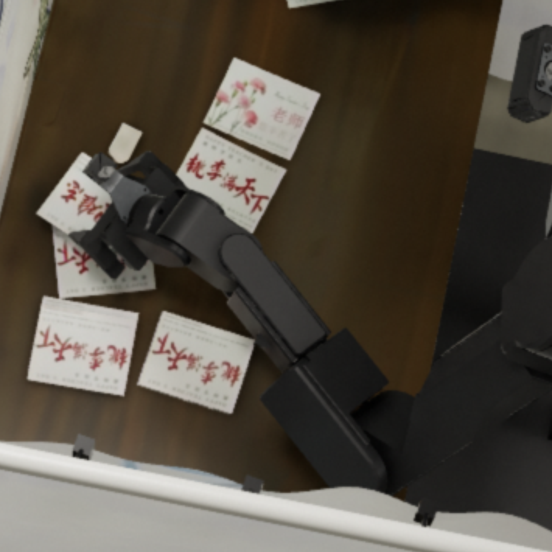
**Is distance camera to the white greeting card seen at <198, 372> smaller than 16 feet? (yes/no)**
Yes

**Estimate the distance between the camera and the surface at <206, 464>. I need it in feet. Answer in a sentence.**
The photo places the surface at <206, 464> at a depth of 11.3 feet.

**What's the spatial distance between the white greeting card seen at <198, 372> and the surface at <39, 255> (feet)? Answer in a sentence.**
The estimated distance from the surface at <39, 255> to the white greeting card seen at <198, 372> is 0.7 feet.

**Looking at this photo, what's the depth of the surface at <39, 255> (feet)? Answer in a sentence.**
From where the picture was taken, the surface at <39, 255> is about 11.5 feet away.

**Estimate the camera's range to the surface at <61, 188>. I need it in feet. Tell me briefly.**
The surface at <61, 188> is at a depth of 11.5 feet.

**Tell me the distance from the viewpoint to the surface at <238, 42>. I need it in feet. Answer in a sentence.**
The distance from the camera to the surface at <238, 42> is 11.8 feet.

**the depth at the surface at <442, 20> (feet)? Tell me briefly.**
The depth of the surface at <442, 20> is 11.9 feet.

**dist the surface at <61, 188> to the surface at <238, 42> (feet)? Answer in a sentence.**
The distance of the surface at <61, 188> from the surface at <238, 42> is about 0.9 feet.

